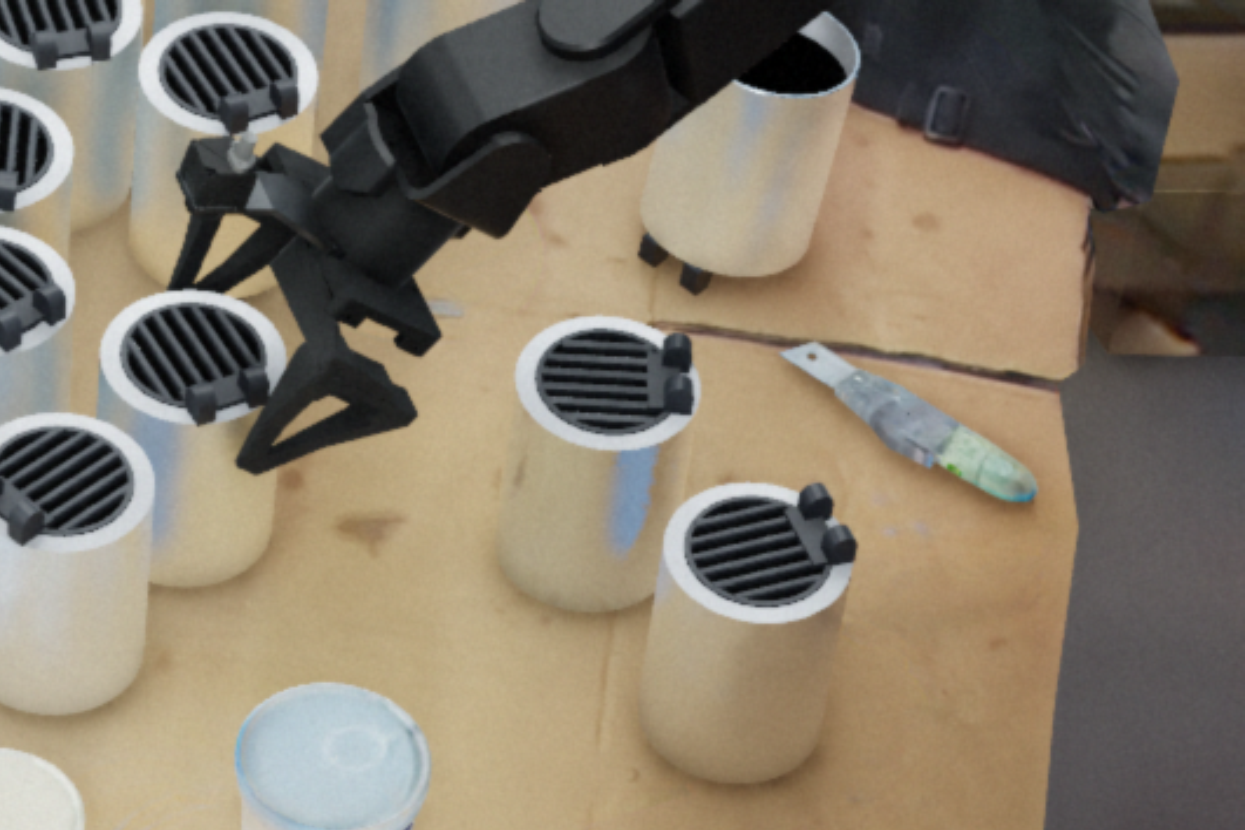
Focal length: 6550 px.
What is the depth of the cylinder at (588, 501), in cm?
299.9
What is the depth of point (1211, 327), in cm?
419.2
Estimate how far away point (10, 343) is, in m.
2.92
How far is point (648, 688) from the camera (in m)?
2.92
